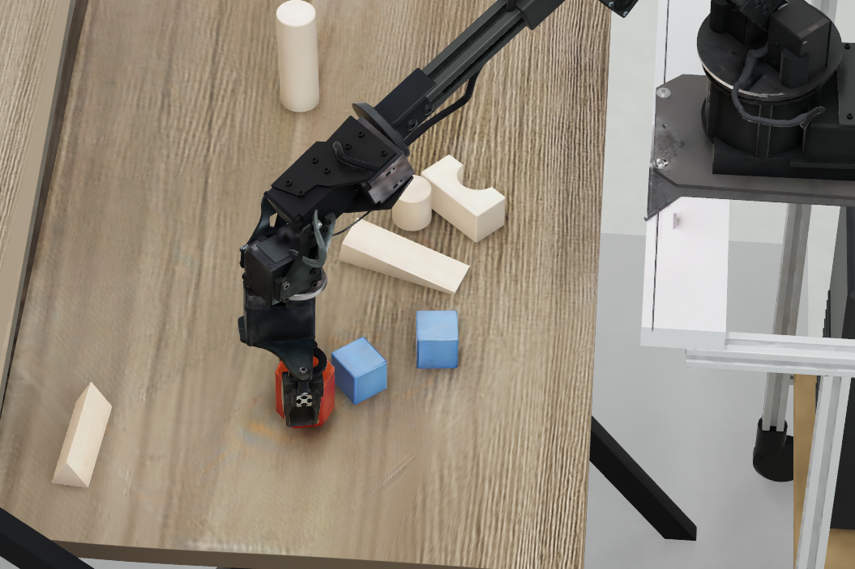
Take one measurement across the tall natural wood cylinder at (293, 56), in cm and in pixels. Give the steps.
Physical span ≈ 2.9 cm
Edge pixels: (278, 57), (317, 55)
Apparent span = √((317 - 278)² + (57 - 55)²) = 39 px
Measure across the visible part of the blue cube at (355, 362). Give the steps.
Physical span ≈ 4.0 cm
Edge pixels: (346, 344), (372, 395)
Apparent span = √((372 - 346)² + (395 - 344)²) = 57 px
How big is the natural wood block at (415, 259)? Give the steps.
Physical span ≈ 9.1 cm
Edge pixels: (345, 238), (465, 275)
Apparent span = √((465 - 345)² + (275 - 238)²) = 126 px
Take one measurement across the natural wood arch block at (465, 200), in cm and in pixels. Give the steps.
Physical span ≈ 6.9 cm
Edge pixels: (425, 169), (500, 227)
Apparent span = √((500 - 425)² + (227 - 169)²) = 95 px
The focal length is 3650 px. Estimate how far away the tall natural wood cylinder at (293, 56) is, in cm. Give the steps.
Depth = focal length · physical span / apparent span = 3650 · 2.9 / 39 = 271.4 cm
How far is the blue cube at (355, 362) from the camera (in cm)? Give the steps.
Depth = focal length · physical span / apparent span = 3650 · 4.0 / 57 = 256.1 cm
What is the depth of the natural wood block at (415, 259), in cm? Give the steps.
Depth = focal length · physical span / apparent span = 3650 · 9.1 / 126 = 263.6 cm
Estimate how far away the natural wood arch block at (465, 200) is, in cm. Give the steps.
Depth = focal length · physical span / apparent span = 3650 · 6.9 / 95 = 265.1 cm
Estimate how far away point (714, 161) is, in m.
2.705
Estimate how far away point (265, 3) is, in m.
2.846
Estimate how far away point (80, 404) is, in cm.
252.7
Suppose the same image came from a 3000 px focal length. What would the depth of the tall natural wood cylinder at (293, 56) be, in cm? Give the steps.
Depth = focal length · physical span / apparent span = 3000 · 2.9 / 39 = 223.1 cm
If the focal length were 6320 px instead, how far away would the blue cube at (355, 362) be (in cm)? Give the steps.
Depth = focal length · physical span / apparent span = 6320 · 4.0 / 57 = 443.5 cm
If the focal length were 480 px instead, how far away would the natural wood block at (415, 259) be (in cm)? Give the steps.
Depth = focal length · physical span / apparent span = 480 · 9.1 / 126 = 34.7 cm
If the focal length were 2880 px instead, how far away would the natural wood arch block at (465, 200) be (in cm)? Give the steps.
Depth = focal length · physical span / apparent span = 2880 · 6.9 / 95 = 209.2 cm
